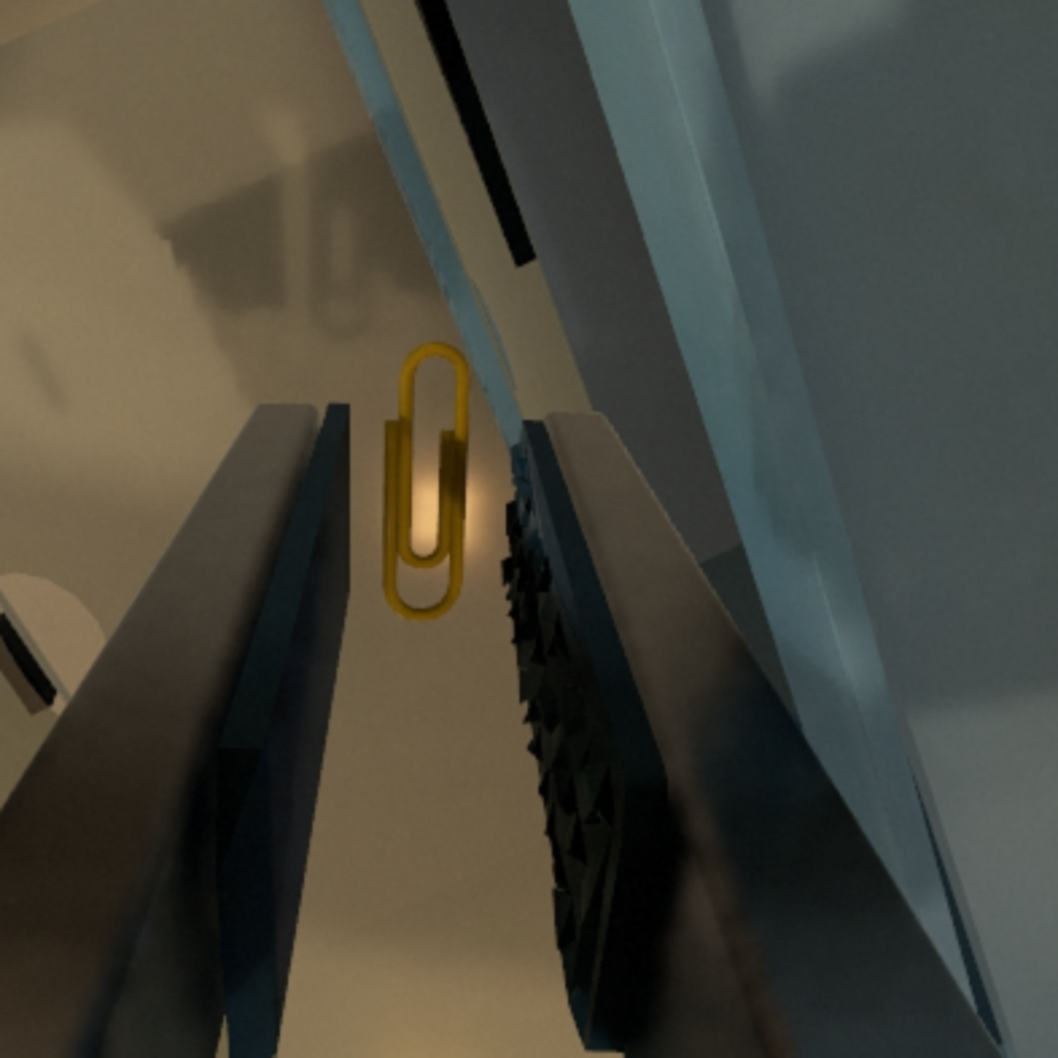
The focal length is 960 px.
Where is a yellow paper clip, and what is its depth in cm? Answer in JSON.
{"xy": [397, 472], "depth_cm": 9.5}
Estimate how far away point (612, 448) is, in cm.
8.1
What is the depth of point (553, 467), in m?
0.078
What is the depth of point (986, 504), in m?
0.055
